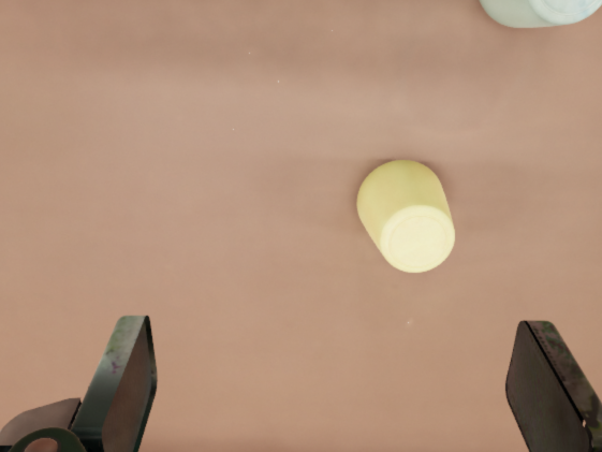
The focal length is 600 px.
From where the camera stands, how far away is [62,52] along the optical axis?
0.476 m

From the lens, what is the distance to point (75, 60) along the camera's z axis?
1.572 feet

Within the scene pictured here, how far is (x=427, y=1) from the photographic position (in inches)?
18.34

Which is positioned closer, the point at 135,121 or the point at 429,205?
the point at 429,205

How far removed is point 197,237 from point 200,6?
7.75 inches

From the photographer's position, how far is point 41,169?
515 millimetres

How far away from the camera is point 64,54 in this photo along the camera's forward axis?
1.565ft

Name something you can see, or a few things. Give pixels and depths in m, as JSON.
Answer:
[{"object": "yellow cup", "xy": [409, 204], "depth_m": 0.450}]

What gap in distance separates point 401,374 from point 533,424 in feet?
1.621

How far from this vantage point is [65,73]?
0.483 m

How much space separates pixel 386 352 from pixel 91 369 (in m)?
0.294

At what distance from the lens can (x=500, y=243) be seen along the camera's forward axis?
0.551 m

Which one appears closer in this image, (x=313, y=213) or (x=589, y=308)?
(x=313, y=213)

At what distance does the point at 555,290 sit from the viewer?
0.572m

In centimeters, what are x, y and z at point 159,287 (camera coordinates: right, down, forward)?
(-13.3, 5.7, 56.3)

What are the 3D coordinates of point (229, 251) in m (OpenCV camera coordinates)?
(-0.066, 0.024, 0.550)

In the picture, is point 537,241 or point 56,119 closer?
point 56,119
